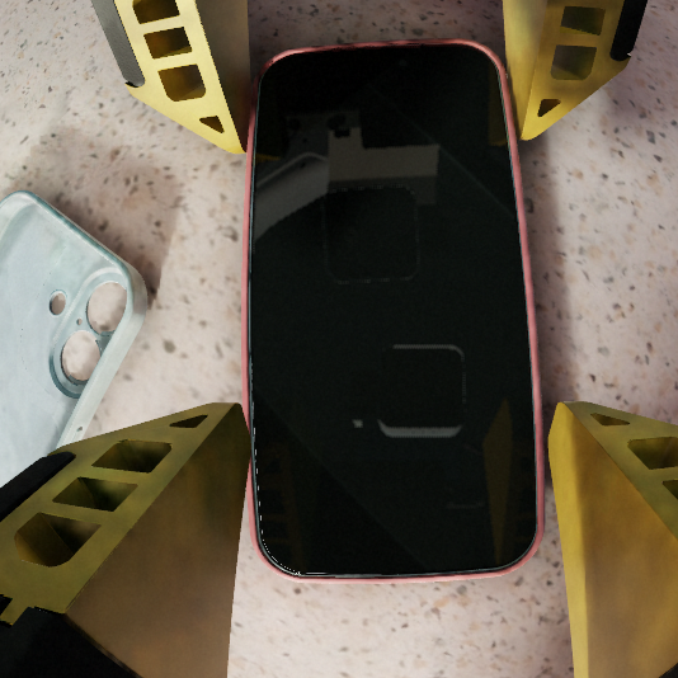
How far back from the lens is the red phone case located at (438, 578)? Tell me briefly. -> The red phone case located at (438, 578) is at a depth of 114 millimetres.
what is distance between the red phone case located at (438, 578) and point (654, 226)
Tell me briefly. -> distance from the red phone case located at (438, 578) to point (654, 226) is roughly 117 millimetres
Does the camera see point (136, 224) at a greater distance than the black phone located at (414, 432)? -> yes
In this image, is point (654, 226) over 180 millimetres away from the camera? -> no
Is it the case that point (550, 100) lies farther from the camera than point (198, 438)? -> yes
